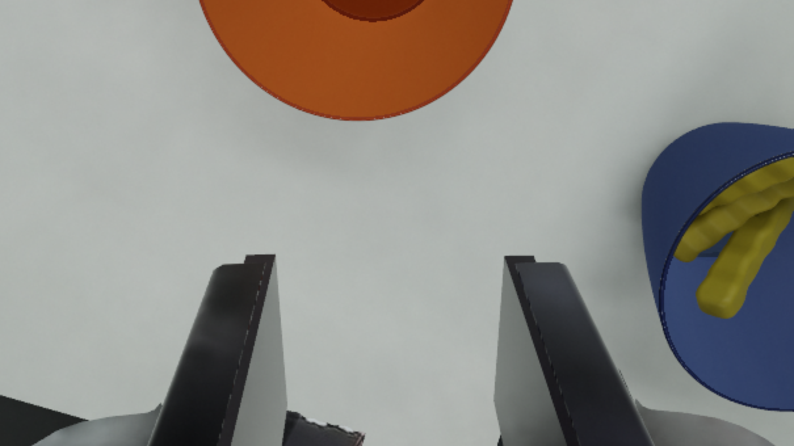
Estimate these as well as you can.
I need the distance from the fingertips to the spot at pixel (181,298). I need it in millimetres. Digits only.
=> 235
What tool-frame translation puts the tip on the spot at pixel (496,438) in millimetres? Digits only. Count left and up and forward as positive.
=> (-48, -164, +187)
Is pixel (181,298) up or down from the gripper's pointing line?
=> down
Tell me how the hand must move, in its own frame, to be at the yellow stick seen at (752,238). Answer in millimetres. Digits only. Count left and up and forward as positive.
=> (-121, -61, +160)
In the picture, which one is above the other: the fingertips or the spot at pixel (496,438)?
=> the fingertips
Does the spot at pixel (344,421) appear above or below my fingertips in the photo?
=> below
